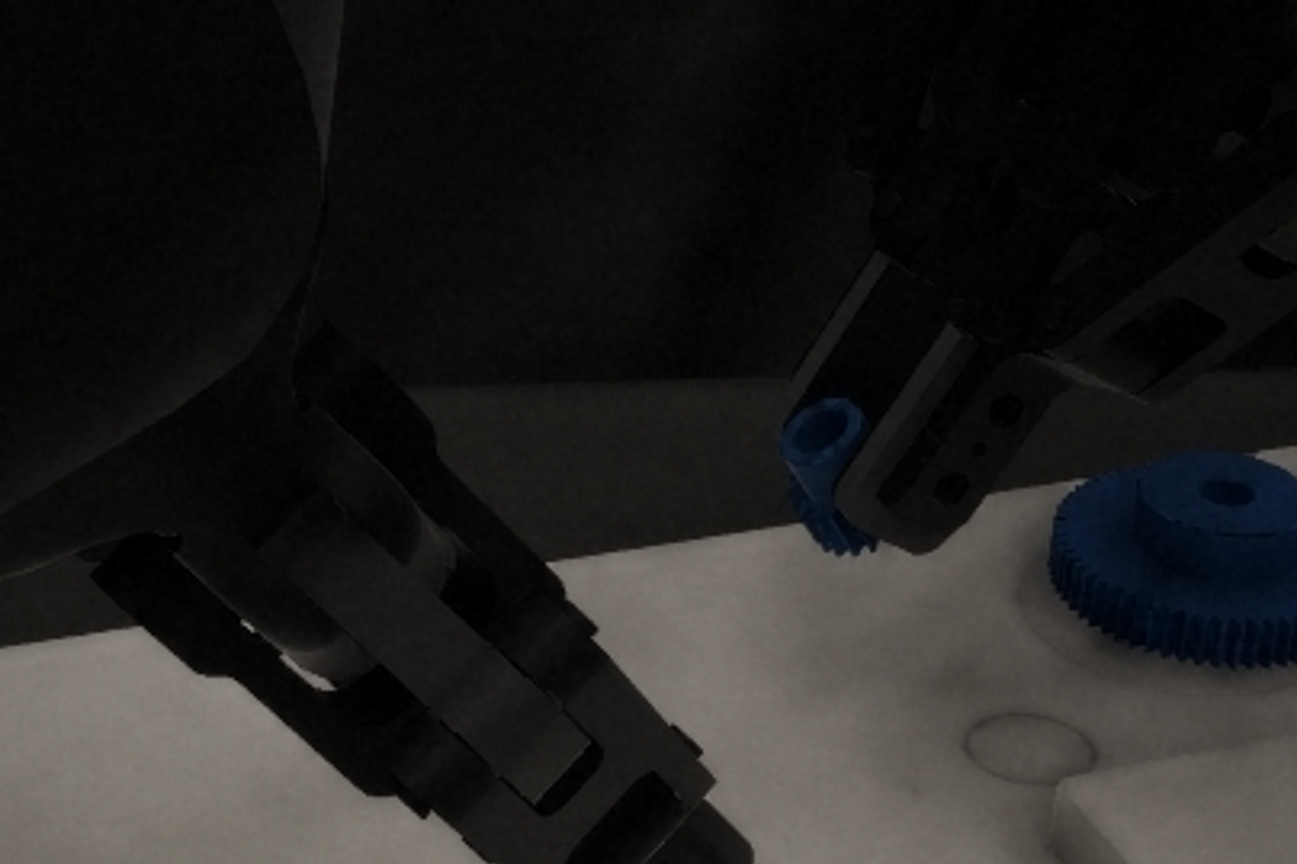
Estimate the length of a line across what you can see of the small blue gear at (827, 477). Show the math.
True size ≈ 2.5 cm
Opposite edges: (821, 401), (834, 549)
Size in pixels = √((834 − 821)² + (549 − 401)²) = 149 px
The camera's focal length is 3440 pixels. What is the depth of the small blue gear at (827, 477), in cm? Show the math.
Depth = focal length × true size ÷ size in pixels = 3440 × 2.5 ÷ 149 = 57.7 cm
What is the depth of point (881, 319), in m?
0.595
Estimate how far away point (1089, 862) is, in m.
0.571
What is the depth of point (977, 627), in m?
0.647
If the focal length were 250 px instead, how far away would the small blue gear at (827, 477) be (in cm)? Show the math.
Depth = focal length × true size ÷ size in pixels = 250 × 2.5 ÷ 149 = 4.2 cm
